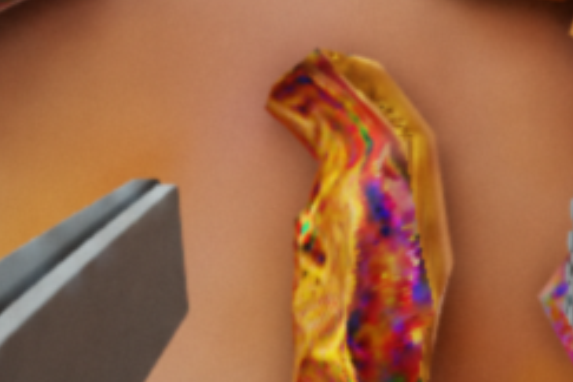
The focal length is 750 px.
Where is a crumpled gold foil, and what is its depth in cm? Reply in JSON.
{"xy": [366, 338], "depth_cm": 16.6}
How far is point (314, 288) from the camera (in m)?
0.183
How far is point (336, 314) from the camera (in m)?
0.173
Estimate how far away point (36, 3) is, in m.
0.189
